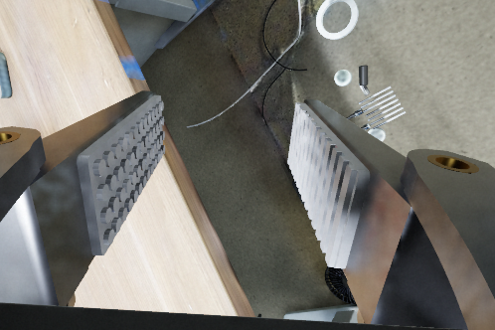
Q: Is the point at (61, 57) left or right of the gripper, and by how much?
A: 0.226 m left.
Q: How much left-right adjustment before the fingers are lined up with the point at (95, 26)?
A: 0.154 m left.
Q: Estimate the distance between the fingertips and the point at (43, 38).
A: 0.425 m.
Q: I'd like the distance from the camera to the point at (61, 57).
A: 0.390 m.
